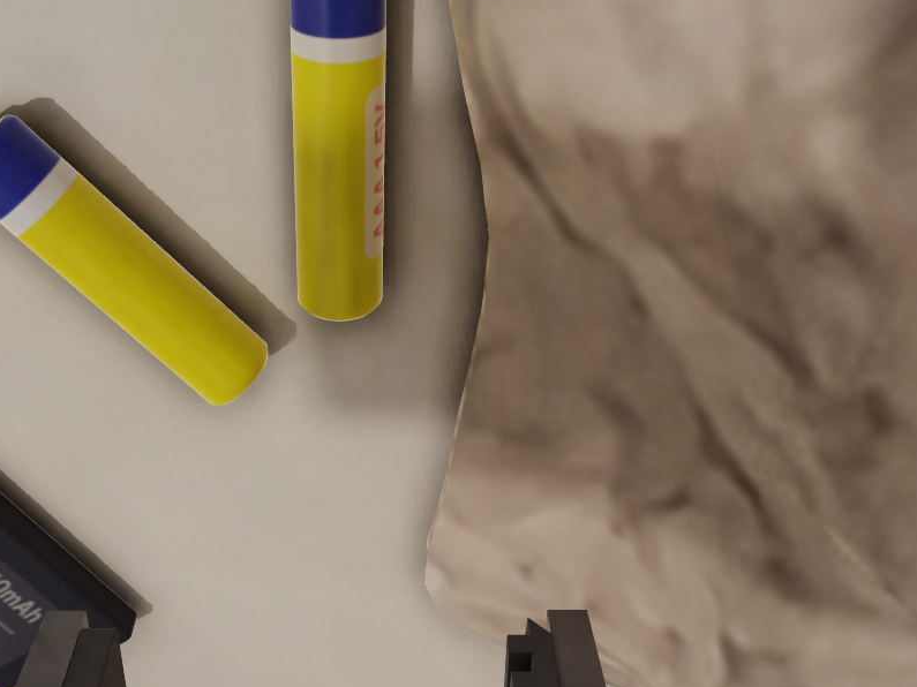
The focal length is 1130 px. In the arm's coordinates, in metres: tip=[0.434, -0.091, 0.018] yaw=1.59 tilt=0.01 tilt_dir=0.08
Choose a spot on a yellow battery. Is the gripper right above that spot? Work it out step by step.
Yellow battery: at (353, 211)
Where the gripper would land: (342, 352)
Gap right in the image ≈ 0.003 m
Gap up in the image ≈ 0.027 m
Image right, in the arm's axes = (cos(yaw), sin(yaw)) = (cos(1.59), sin(1.59)) = (-0.019, 1.000)
Image up, in the arm's axes = (-sin(yaw), cos(yaw)) = (-1.000, -0.019)
Move = gap right × image right + gap up × image up = 0.003 × (-0.019, 1.000) + 0.027 × (-1.000, -0.019) = (-0.027, 0.002) m
New position = tip + move = (0.434, -0.091) + (-0.027, 0.002) = (0.407, -0.089) m
Length of the move = √((-0.027)² + 0.002²) = 0.027 m
Lined up (within 0.02 m)? 0.027 ≥ 0.02, so no
